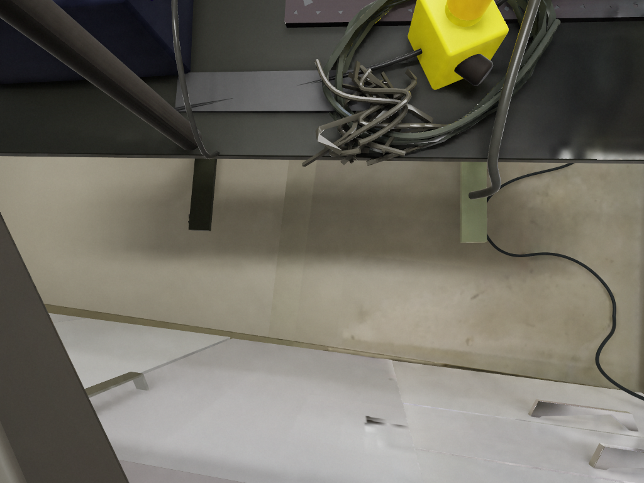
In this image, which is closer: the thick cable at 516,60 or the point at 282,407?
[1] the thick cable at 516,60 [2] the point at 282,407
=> 1
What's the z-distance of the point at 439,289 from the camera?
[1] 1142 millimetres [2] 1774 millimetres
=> 1
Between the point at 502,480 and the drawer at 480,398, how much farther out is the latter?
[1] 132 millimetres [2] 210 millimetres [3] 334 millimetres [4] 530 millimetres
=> 3
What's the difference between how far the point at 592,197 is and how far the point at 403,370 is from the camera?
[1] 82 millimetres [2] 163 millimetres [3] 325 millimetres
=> 2
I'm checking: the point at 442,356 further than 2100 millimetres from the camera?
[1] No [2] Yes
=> 1
